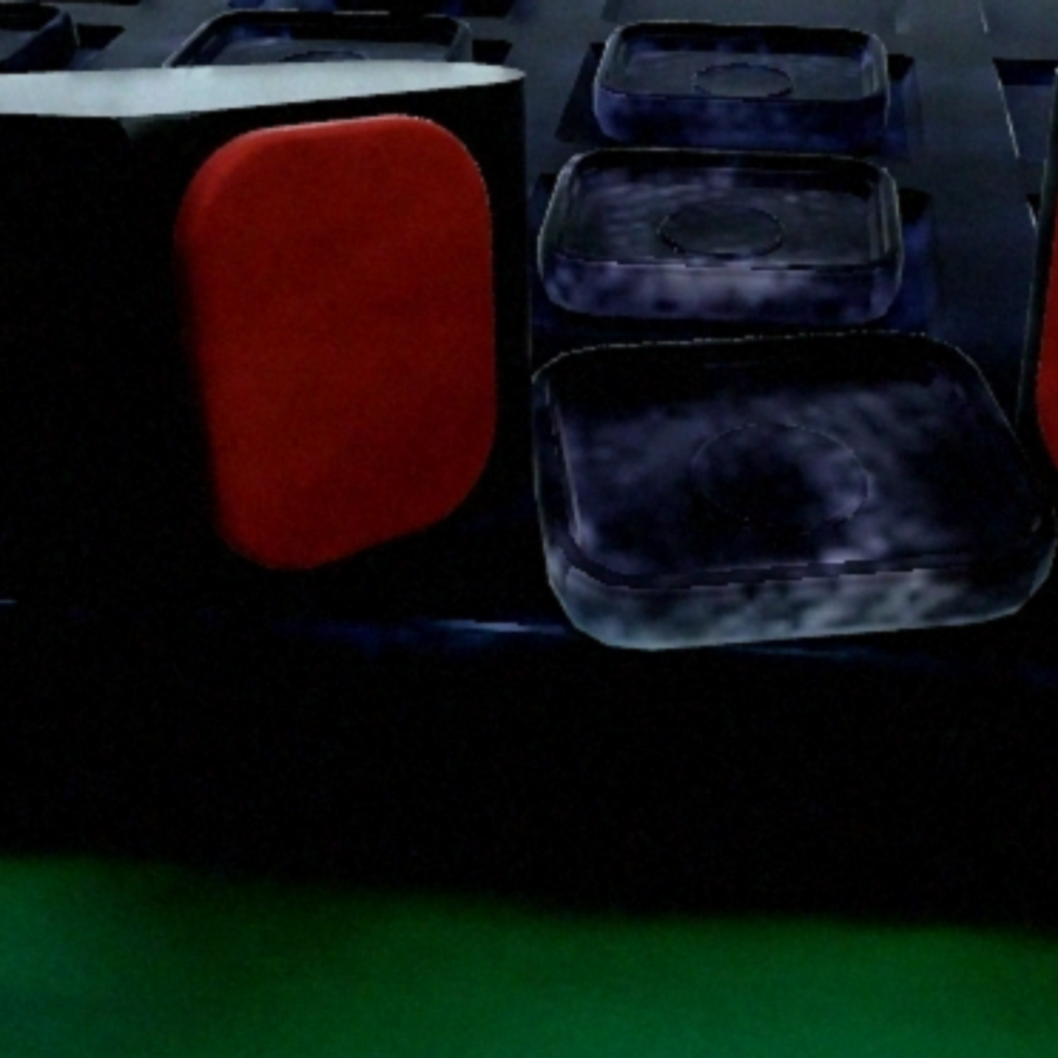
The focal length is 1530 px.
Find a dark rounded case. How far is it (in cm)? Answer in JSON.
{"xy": [820, 228], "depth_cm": 21.5}
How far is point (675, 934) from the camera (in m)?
0.15
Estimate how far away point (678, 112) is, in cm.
24.5
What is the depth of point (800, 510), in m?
0.15
